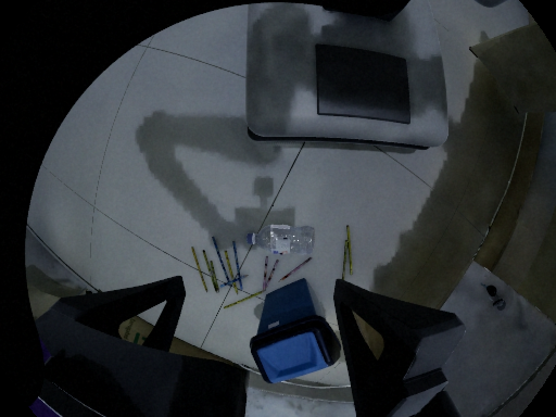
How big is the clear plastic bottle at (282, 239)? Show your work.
Real size ≈ 17.5 cm
Edge pixels: (251, 239), (314, 239)
Size in pixels = 314 − 251 = 63 px
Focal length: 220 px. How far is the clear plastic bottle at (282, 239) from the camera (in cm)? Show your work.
Distance = focal length × real size / size in pixels = 220 × 17.5 / 63 = 61.1 cm
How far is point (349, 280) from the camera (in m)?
0.686
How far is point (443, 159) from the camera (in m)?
0.575
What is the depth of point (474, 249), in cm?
66.2
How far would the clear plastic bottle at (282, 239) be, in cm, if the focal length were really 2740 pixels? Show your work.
Distance = focal length × real size / size in pixels = 2740 × 17.5 / 63 = 761.1 cm
